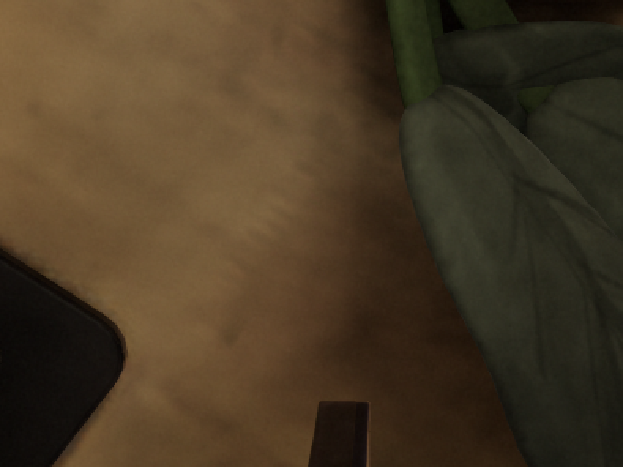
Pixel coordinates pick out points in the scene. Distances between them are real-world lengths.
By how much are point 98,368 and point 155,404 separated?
0.046ft

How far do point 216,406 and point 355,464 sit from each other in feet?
0.306

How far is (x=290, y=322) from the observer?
0.732 ft

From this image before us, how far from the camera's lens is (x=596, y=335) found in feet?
0.559

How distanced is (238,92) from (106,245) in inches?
1.54

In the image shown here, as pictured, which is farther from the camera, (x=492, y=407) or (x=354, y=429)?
(x=492, y=407)

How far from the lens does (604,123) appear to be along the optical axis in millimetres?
194

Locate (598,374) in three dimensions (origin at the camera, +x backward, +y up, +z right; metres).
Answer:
(-0.167, -0.021, 0.043)

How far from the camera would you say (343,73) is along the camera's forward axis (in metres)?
0.214

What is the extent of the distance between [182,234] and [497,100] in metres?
0.068

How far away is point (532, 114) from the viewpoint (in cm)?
19.3

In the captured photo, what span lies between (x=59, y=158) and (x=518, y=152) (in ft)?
0.301

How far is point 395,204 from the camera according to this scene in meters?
0.218

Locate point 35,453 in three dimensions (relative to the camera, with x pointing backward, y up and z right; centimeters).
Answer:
(-22.4, -4.2, -5.3)

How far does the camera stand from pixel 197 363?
0.226m

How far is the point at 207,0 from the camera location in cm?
21.3

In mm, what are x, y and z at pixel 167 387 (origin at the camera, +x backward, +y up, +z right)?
(-227, -30, -28)

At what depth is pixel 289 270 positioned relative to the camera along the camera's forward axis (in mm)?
221
